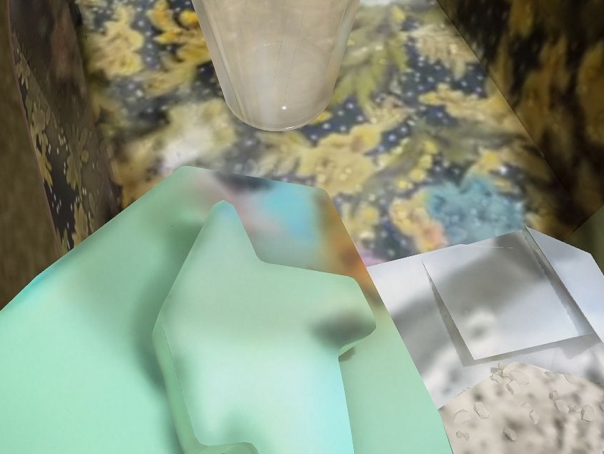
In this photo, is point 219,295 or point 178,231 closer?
point 219,295

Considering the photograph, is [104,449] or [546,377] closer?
[104,449]

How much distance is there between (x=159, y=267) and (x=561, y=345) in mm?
160

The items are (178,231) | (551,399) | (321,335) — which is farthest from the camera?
(551,399)

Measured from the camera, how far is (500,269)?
8.67 inches

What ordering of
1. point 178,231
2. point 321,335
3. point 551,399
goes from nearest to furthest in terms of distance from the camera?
point 321,335, point 178,231, point 551,399

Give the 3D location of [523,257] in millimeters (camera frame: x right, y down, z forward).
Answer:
(78, 11, 221)

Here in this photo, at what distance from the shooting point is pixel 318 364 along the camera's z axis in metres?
0.109

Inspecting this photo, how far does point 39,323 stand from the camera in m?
0.127

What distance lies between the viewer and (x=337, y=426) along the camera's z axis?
0.106m

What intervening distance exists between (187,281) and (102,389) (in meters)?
0.029

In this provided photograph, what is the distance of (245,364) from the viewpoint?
10.7 centimetres

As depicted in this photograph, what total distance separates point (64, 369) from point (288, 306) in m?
0.049

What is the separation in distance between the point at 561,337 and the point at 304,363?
0.140 m

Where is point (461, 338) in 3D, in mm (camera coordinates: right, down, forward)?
(58, 40, 228)

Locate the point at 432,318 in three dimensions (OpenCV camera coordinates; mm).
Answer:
(47, 33, 227)

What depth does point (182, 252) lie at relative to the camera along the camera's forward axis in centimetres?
13.4

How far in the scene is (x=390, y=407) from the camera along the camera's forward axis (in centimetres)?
12.4

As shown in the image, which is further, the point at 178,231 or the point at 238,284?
the point at 178,231

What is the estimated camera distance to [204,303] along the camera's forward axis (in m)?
0.113

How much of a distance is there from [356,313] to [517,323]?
4.90 inches

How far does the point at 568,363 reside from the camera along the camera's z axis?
22.6cm
